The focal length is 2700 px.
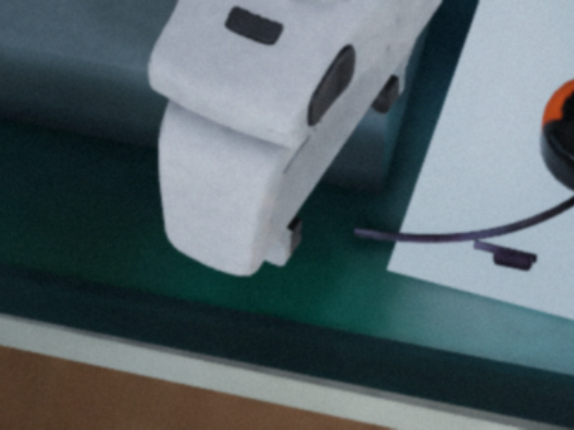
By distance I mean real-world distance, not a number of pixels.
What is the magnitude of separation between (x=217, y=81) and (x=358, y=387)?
0.34 metres

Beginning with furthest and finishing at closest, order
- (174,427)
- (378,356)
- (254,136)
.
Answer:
(174,427) → (378,356) → (254,136)

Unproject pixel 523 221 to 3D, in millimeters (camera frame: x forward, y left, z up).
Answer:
(1299, -114, -3)

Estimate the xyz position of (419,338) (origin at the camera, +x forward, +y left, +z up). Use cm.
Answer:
(126.8, -6.2, -5.8)

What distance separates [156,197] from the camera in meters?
1.31

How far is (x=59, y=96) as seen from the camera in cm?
131.5

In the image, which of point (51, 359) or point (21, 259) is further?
point (51, 359)

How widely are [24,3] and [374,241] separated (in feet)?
0.67

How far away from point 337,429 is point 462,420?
0.82 metres

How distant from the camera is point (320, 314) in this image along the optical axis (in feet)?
4.19

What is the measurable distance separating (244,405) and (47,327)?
0.81 metres

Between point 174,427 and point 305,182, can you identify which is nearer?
point 305,182

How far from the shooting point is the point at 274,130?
0.98 m

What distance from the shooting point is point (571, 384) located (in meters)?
1.25

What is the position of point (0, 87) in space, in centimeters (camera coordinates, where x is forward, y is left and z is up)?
(132.1, 14.0, 6.3)

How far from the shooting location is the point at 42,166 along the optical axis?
4.348 ft

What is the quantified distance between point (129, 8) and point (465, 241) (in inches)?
7.79

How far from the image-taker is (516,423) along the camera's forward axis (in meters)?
1.28

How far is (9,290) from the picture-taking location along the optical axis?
4.249 feet

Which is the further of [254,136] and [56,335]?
[56,335]

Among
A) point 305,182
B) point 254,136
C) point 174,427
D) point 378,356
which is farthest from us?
point 174,427

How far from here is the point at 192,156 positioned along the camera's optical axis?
1.01m

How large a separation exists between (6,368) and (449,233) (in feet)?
2.94
